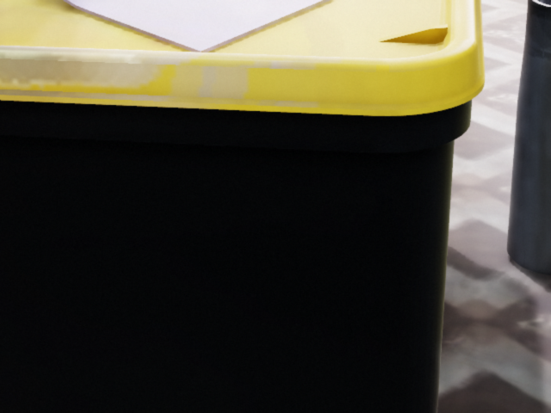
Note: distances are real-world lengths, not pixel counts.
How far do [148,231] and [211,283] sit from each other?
4.7 cm

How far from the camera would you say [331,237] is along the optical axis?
62.0cm

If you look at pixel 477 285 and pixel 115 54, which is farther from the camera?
pixel 477 285

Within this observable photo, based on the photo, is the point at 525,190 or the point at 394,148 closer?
the point at 394,148

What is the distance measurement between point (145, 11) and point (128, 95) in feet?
0.353

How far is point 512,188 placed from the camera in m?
1.055

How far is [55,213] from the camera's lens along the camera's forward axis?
63.8 centimetres

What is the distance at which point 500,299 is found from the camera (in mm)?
1020

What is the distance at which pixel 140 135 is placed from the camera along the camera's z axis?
0.594m

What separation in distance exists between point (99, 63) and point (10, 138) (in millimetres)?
74

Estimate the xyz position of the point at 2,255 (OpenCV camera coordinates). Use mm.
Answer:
(-159, 29, 660)

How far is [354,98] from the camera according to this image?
0.564 meters

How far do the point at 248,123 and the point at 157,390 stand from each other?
204 millimetres

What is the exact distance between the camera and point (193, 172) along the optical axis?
610 millimetres

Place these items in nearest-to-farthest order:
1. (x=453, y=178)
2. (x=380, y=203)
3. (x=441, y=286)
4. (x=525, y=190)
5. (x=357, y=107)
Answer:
(x=357, y=107), (x=380, y=203), (x=441, y=286), (x=525, y=190), (x=453, y=178)

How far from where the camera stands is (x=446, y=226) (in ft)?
2.082

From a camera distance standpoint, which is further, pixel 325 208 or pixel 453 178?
pixel 453 178

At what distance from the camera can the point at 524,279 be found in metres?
1.052

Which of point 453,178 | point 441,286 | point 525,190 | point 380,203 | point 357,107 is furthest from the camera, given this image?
point 453,178

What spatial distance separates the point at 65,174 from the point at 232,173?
0.093 m

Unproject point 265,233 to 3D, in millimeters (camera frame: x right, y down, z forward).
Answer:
(-5, 15, 625)

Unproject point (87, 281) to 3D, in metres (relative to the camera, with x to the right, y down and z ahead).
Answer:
(-0.109, 0.044, 0.662)

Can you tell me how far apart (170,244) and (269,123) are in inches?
4.07
